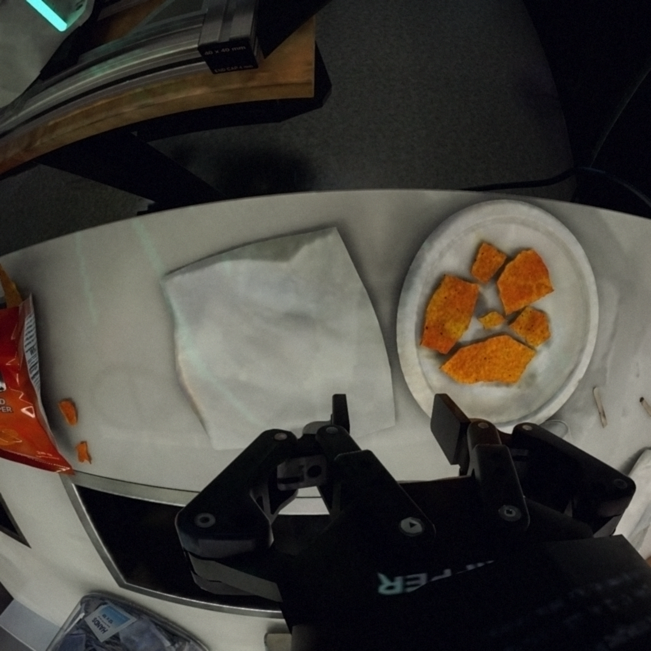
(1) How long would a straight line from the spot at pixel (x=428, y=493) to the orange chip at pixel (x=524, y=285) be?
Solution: Approximately 0.157m
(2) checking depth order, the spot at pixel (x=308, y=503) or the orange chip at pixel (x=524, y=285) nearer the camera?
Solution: The orange chip at pixel (x=524, y=285)
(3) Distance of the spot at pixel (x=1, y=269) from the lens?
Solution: Approximately 0.167m
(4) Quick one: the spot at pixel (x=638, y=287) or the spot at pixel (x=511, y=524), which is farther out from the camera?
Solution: The spot at pixel (x=638, y=287)
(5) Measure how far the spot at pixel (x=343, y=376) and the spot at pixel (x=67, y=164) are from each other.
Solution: Approximately 0.425m
